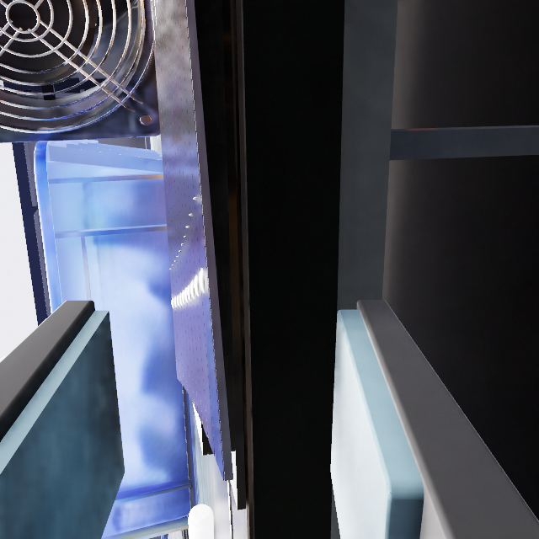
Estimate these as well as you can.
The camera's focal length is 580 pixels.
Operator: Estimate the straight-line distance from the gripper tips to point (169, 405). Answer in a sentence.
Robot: From the end effector fingertips to point (169, 405) it is 35.4cm.
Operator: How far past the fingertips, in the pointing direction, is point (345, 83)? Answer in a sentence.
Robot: Only counting the approach direction, point (345, 83) is forward of the fingertip plane by 13.2cm.
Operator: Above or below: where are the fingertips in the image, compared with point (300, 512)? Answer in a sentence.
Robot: In the image, the fingertips are above point (300, 512).
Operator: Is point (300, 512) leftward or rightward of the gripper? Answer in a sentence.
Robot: To bring the tool in line with point (300, 512), nudge it right.
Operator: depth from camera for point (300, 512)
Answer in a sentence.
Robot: Point (300, 512) lies at roughly 17.3cm from the camera.
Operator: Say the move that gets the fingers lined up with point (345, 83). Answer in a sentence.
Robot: The planar move that aligns the end effector with point (345, 83) is 3.3cm right and 4.2cm up.
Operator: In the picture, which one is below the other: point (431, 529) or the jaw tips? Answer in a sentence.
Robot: In the picture, point (431, 529) is below the jaw tips.
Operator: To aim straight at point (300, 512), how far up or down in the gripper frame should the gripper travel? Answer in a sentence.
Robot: On the wrist cam picture, point (300, 512) is away from where the fingers aim, vertically, by 7.9cm down.
